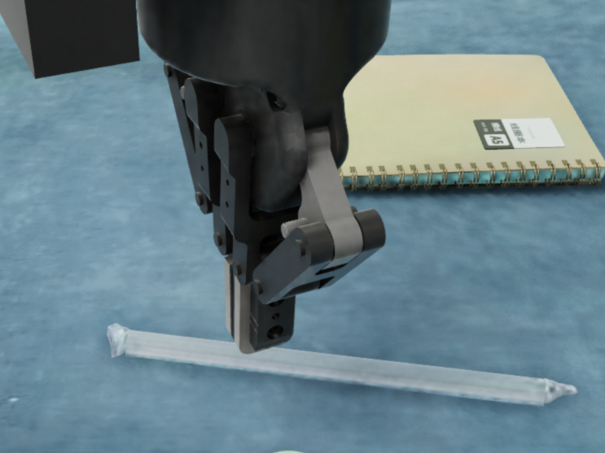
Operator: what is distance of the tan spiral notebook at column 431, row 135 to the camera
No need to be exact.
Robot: 25 inches
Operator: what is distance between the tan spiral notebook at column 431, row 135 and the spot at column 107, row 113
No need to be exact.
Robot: 8 inches
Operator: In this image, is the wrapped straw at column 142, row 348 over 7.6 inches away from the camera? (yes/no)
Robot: yes
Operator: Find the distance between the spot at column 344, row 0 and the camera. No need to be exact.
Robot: 11 inches
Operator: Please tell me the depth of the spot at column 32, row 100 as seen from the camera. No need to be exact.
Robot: 26 inches
